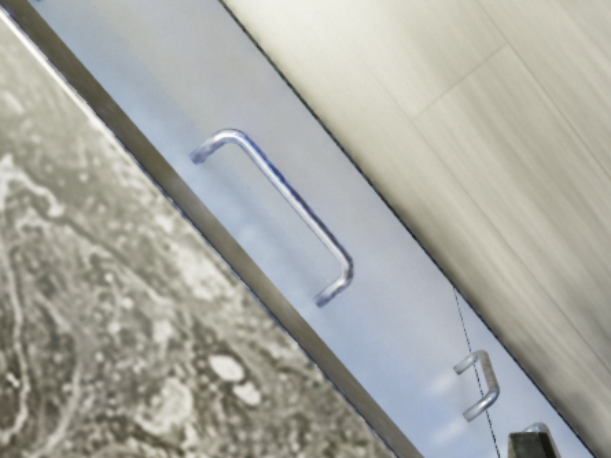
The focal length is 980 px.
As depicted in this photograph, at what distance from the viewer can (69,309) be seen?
0.42 metres

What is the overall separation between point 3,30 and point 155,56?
0.803 ft

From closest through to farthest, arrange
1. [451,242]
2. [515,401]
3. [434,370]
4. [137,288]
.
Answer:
[137,288], [434,370], [515,401], [451,242]

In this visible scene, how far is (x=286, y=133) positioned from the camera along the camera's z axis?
34.89 inches

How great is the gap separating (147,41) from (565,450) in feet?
2.08

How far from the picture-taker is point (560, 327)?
1.24m

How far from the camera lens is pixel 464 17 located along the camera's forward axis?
1183 mm

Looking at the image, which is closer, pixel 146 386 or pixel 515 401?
pixel 146 386

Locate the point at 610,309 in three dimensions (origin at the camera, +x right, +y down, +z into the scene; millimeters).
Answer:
(395, 104, 1232)

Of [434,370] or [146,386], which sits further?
[434,370]

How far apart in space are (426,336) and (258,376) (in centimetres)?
37.4

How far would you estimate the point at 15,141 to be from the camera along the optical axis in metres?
0.41

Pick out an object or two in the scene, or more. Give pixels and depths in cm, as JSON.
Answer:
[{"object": "cabinet door", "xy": [186, 50], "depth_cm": 75.0}]

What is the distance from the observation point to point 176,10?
0.84m

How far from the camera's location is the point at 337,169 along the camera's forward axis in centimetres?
101.4

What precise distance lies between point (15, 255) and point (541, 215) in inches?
35.59

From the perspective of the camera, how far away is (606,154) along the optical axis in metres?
1.20

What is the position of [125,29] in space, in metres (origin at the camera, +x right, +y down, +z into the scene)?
(-0.108, -0.121, 0.622)
